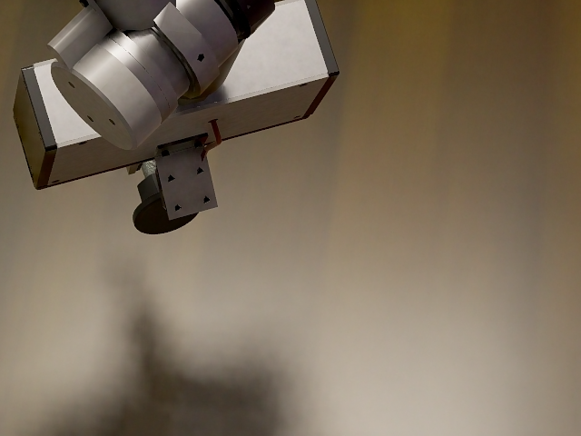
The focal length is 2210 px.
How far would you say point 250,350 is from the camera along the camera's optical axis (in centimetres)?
133.2

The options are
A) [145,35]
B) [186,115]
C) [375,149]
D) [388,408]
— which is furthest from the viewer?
[375,149]

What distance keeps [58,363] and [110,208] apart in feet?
0.37

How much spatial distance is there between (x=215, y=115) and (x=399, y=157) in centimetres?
31.3

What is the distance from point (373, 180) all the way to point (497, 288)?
0.352ft

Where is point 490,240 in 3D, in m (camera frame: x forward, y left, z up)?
(1.375, -0.124, -0.014)

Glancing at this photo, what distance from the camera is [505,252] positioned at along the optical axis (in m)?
1.37

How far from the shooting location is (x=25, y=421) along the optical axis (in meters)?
1.30

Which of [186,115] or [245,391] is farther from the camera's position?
[245,391]

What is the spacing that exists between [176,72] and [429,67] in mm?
524

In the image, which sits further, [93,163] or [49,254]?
[49,254]

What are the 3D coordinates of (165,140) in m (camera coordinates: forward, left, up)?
(1.129, 0.064, 0.040)

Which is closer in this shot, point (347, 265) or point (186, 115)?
point (186, 115)

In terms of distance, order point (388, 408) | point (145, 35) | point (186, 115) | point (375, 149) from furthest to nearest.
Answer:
point (375, 149) > point (388, 408) > point (186, 115) > point (145, 35)

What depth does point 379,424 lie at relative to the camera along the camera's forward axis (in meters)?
1.31

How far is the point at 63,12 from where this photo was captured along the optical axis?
1.46 m

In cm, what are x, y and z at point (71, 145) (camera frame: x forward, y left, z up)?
(107.7, 10.7, 3.5)

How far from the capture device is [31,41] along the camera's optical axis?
1.45 metres

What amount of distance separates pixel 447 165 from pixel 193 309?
190 millimetres

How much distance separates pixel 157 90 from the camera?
931 mm

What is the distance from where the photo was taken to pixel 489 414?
131.3cm

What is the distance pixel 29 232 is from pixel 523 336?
1.019 ft

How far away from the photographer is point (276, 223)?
1378 mm
